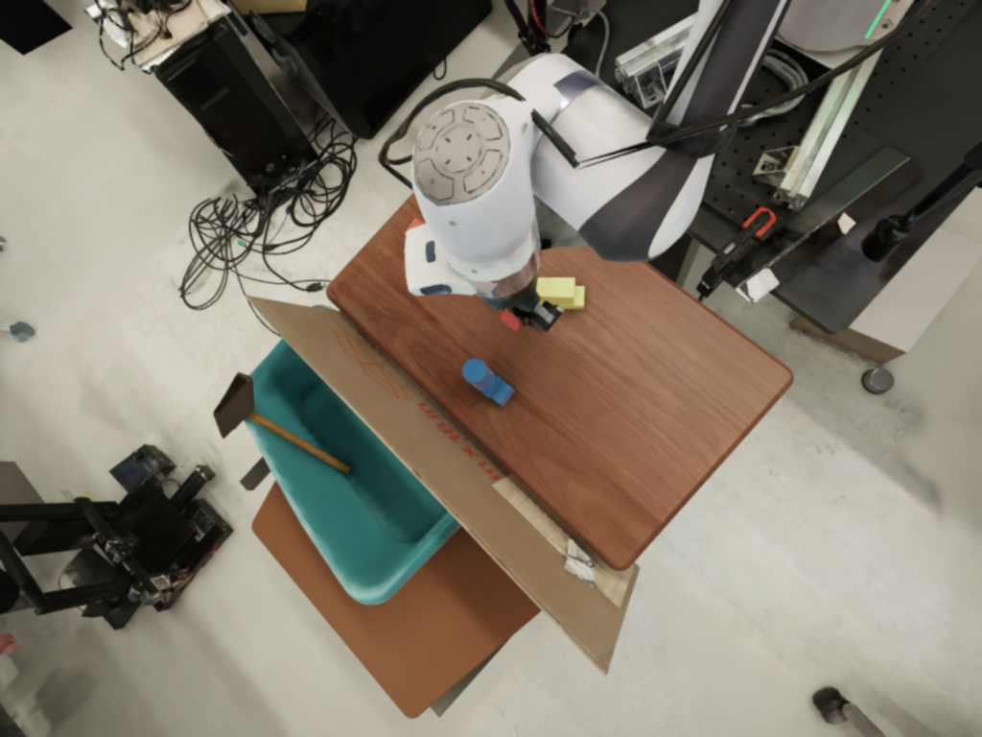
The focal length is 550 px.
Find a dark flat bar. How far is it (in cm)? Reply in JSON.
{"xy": [843, 204], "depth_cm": 74.1}
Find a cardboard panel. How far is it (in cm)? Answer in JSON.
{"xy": [478, 503], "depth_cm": 65.1}
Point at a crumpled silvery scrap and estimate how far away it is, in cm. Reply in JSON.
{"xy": [584, 567], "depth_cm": 68.1}
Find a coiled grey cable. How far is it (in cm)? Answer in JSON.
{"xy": [782, 67], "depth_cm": 78.5}
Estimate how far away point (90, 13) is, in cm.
138.7
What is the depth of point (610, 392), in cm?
74.0
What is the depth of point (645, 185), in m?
0.366
